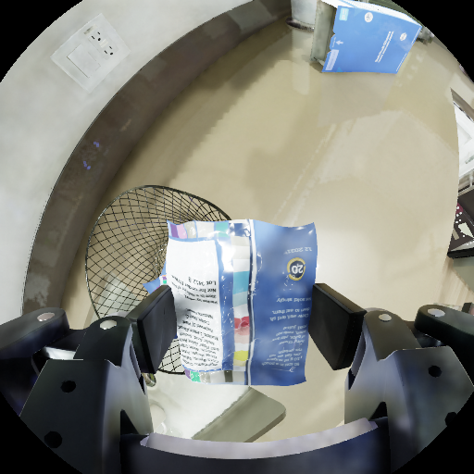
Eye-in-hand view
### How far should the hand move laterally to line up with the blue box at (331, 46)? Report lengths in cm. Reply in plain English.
Just about 16.7 centimeters right.

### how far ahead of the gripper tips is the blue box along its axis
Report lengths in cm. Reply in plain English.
Estimated 12.4 centimeters.

